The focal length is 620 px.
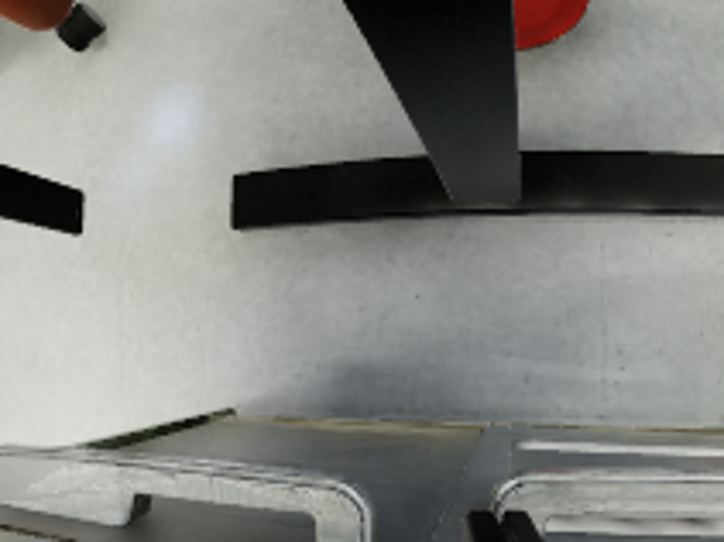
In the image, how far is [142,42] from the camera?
0.835 metres

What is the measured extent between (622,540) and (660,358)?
433 millimetres

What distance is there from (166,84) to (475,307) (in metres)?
0.514

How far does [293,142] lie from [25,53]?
1.768 ft

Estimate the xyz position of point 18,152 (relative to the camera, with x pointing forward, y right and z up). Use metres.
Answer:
(0.878, -0.536, 0.207)

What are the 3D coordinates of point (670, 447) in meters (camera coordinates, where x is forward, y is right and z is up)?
(0.497, 0.279, -0.151)

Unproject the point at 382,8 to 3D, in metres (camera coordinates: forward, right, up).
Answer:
(0.258, 0.008, 0.116)

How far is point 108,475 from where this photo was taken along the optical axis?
11.29 inches

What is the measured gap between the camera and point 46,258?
841mm

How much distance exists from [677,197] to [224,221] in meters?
0.528

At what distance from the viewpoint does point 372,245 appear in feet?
2.353

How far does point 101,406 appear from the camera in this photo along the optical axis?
793mm

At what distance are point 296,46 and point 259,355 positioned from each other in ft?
1.292

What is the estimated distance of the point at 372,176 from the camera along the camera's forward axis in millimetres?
688

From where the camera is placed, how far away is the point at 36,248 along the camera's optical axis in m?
0.848

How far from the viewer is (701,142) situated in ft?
2.084

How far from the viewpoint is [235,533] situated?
0.285m
